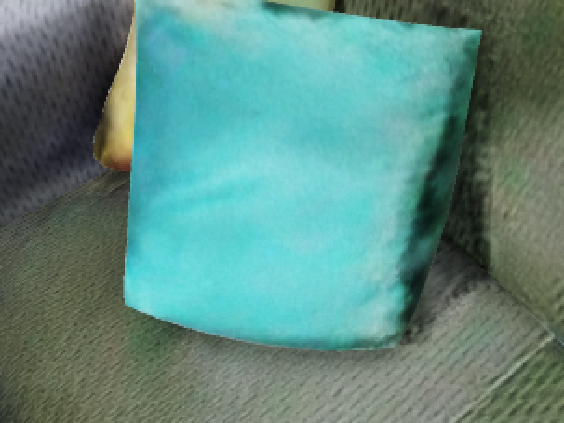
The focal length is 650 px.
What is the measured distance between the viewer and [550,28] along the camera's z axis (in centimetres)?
57.9

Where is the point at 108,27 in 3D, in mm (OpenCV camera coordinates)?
(-197, -205, 738)

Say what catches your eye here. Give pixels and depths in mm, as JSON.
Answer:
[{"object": "teal pillow", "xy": [259, 107], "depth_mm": 545}]

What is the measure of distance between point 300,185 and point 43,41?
34.2 centimetres

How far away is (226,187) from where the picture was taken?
0.543 m

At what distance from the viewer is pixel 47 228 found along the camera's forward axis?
73.4 centimetres

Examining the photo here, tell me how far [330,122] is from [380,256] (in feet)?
0.420

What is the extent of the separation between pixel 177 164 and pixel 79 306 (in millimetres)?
214

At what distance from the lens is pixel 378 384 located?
61.0 cm

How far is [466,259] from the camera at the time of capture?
712mm

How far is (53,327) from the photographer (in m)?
0.634

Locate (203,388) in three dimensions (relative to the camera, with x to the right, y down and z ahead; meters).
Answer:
(-0.075, 0.168, 0.594)

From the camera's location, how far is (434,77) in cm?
59.7

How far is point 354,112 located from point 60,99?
37.0 cm

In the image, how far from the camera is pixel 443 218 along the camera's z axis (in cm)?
63.1
